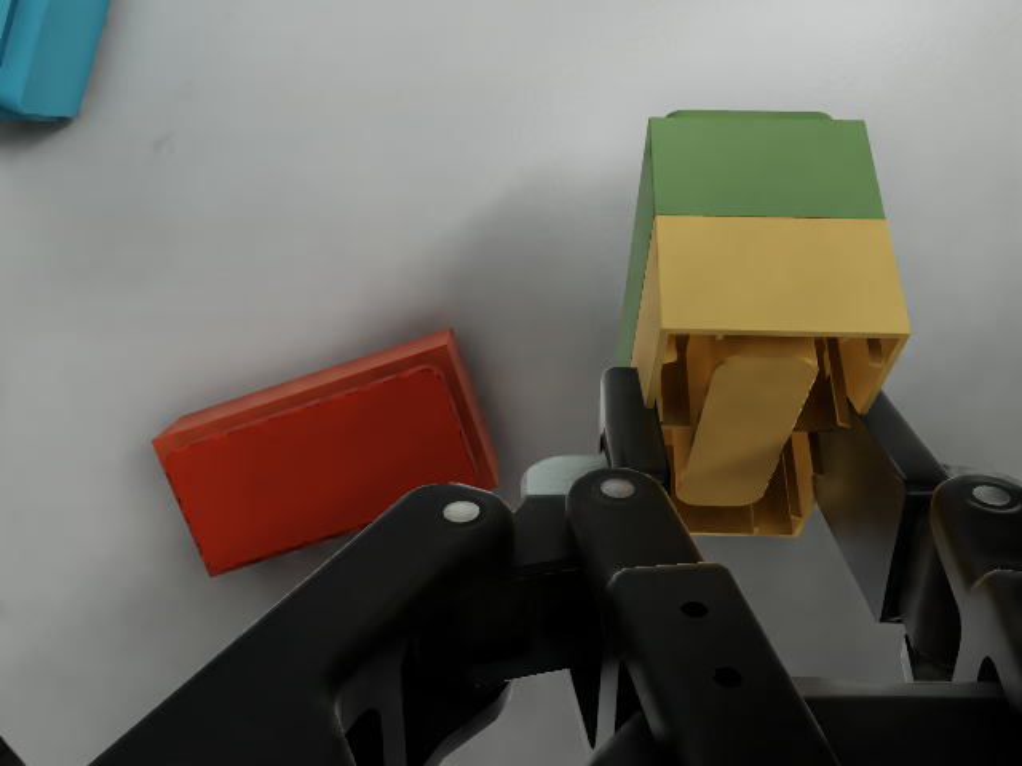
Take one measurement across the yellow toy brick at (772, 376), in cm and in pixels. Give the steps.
Physical size ~ 3.3 cm
Edges: (638, 374), (885, 379)
Apparent size = sqrt((885 - 638)**2 + (379 - 374)**2) = 247 px
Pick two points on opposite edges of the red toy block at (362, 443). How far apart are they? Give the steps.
Physical size ~ 6.4 cm
Edges: (178, 504), (480, 405)
Apparent size = sqrt((480 - 178)**2 + (504 - 405)**2) = 318 px
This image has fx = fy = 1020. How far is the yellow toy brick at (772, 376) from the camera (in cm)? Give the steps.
Depth = focal length * physical size / apparent size = 1020 * 3.3 / 247 = 13.6 cm
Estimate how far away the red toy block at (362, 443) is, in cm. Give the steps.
Depth = focal length * physical size / apparent size = 1020 * 6.4 / 318 = 20.5 cm
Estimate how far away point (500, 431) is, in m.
0.23
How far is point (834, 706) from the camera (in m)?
0.09
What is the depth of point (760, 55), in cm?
20.8
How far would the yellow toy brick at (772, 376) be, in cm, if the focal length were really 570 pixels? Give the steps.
Depth = focal length * physical size / apparent size = 570 * 3.3 / 247 = 7.6 cm
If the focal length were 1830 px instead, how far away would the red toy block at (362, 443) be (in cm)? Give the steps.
Depth = focal length * physical size / apparent size = 1830 * 6.4 / 318 = 36.8 cm
